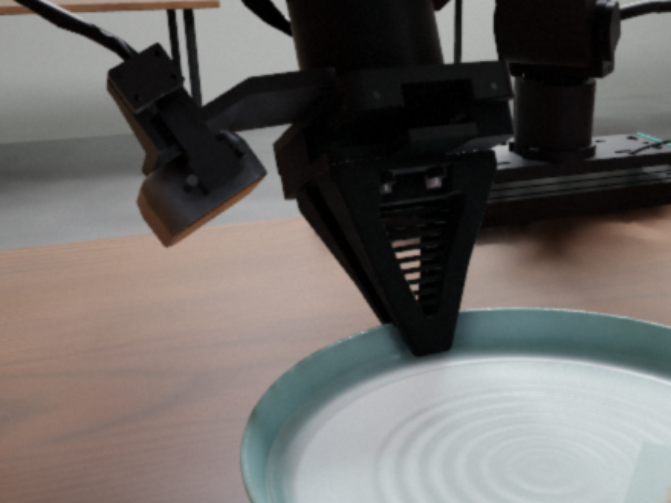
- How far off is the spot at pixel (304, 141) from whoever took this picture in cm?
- Somewhere near 32.6 centimeters.
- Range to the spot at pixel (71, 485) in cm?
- Close to 36.5 centimeters.
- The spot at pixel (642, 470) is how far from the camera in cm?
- The depth is 25.2 centimeters.
